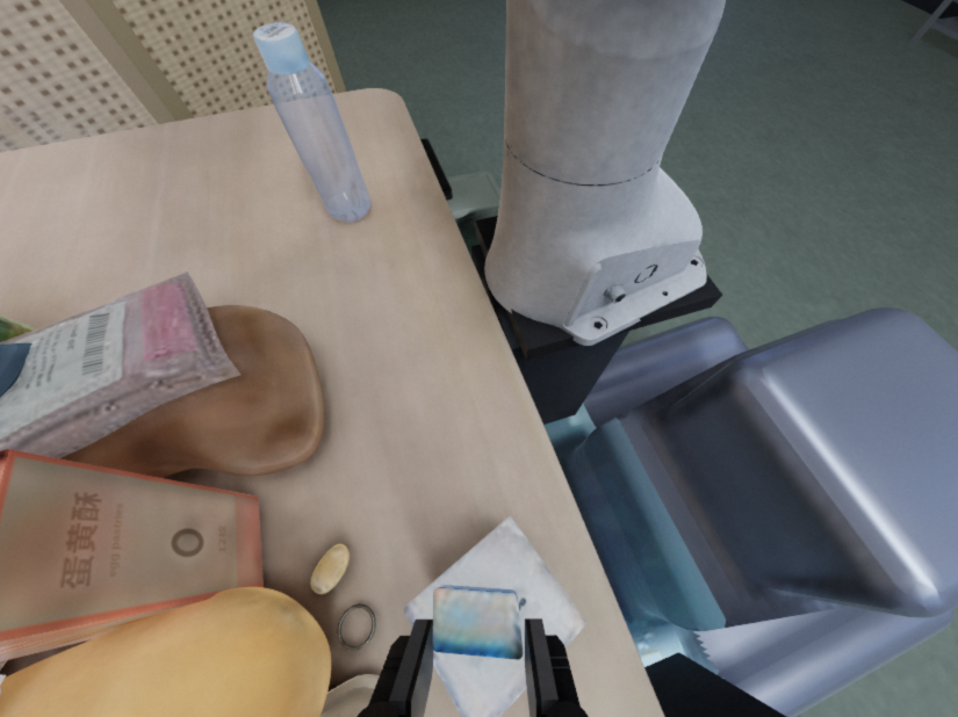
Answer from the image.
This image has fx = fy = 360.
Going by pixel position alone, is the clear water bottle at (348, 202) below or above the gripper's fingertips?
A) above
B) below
A) above
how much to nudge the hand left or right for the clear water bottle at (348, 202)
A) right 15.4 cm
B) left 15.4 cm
B) left 15.4 cm
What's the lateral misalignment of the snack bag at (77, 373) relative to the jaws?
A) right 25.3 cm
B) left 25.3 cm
B) left 25.3 cm
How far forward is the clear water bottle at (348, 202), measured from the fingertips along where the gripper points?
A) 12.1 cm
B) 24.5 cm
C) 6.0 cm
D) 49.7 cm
B) 24.5 cm
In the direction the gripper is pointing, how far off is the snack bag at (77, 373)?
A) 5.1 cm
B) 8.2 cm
B) 8.2 cm
